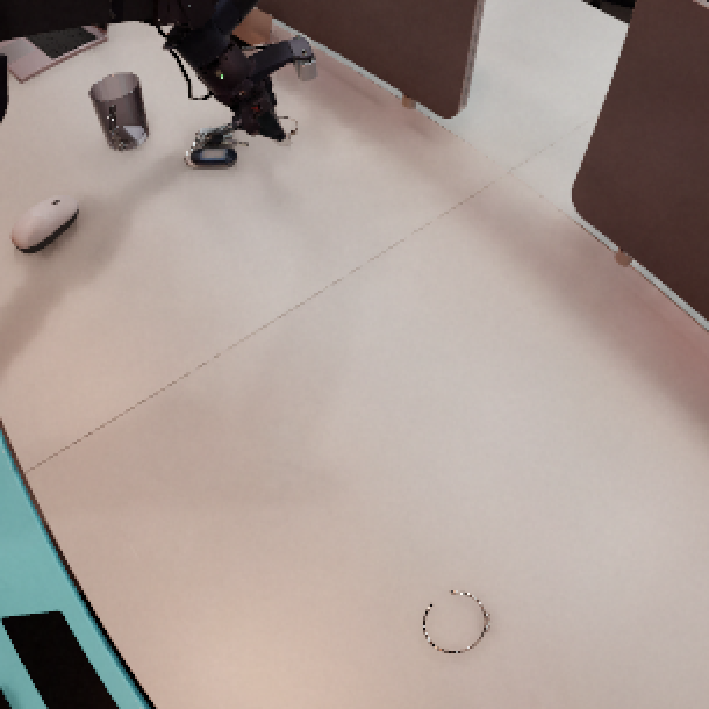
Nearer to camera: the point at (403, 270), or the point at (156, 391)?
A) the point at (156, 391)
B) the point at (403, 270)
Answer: A)
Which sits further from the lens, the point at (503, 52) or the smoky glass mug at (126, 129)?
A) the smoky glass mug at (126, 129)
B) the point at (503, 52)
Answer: B)
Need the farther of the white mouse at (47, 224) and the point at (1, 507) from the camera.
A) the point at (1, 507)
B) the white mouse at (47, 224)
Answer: B)
